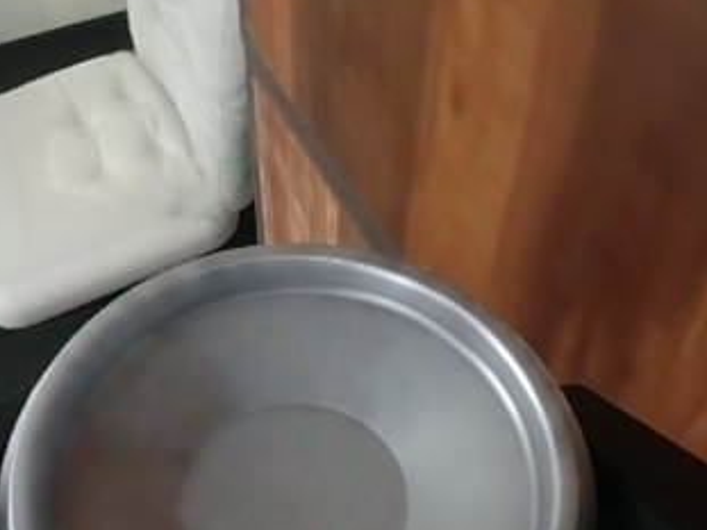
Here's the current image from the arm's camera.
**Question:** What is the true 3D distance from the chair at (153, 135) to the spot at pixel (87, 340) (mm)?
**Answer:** 1933

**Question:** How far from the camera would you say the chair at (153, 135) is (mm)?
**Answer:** 1936

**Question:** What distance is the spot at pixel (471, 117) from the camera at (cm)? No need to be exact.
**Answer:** 25

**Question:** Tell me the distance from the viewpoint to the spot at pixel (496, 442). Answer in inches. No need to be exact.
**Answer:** 3

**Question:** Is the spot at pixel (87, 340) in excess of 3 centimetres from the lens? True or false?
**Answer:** True.

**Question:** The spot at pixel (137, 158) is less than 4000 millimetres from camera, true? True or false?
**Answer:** True.

